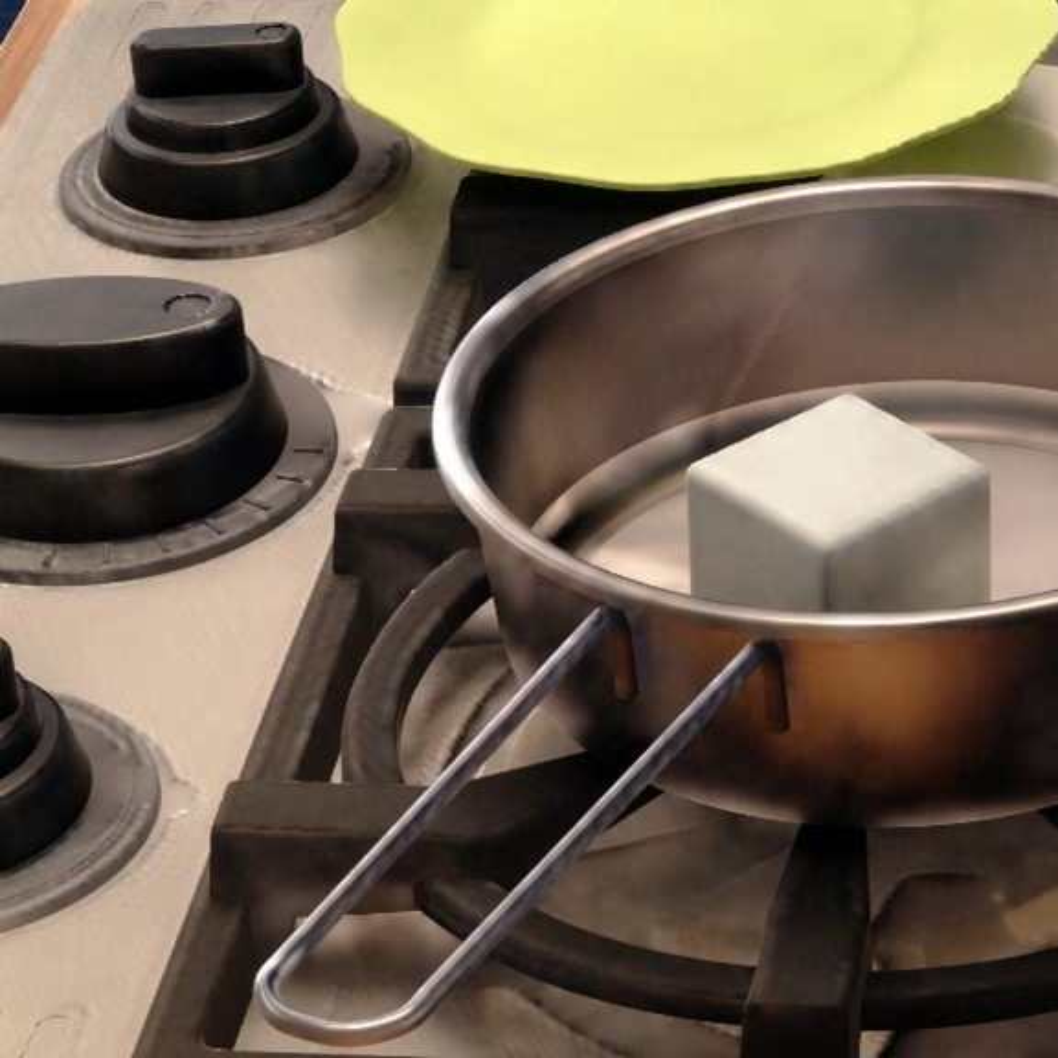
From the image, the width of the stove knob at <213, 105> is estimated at 3 centimetres.
